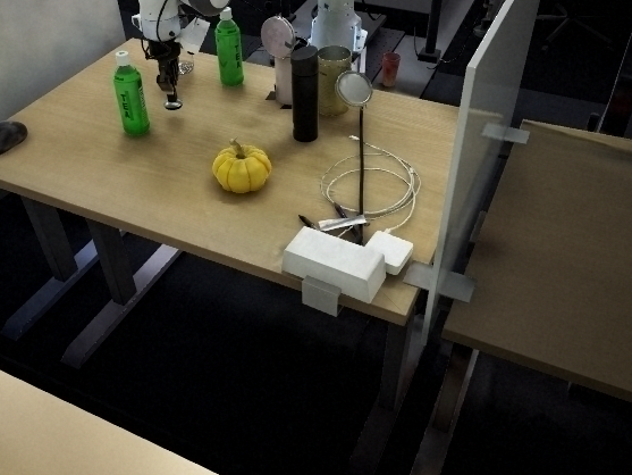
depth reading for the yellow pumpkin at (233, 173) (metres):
1.31
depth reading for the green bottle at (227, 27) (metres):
1.60
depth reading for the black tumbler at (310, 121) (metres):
1.46
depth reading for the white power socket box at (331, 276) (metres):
1.11
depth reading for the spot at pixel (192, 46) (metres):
1.39
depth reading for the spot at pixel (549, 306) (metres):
1.11
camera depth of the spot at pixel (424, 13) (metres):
2.10
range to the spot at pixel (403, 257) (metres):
1.16
